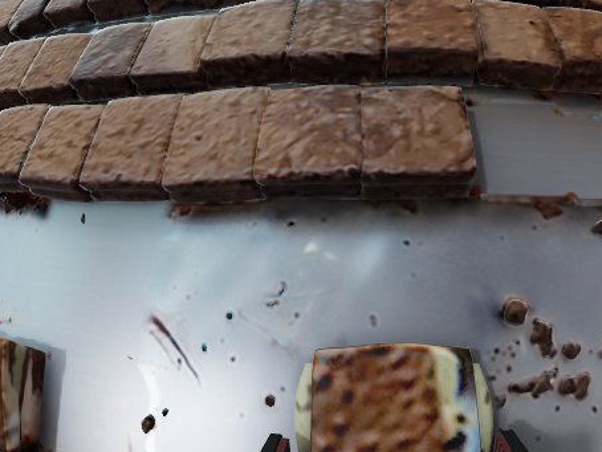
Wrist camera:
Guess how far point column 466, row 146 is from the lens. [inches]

7.5 in.

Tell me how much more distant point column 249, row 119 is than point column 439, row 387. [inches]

2.6 in.

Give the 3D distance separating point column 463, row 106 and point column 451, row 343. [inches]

4.8 in.

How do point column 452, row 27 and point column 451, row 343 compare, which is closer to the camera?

Point column 451, row 343.

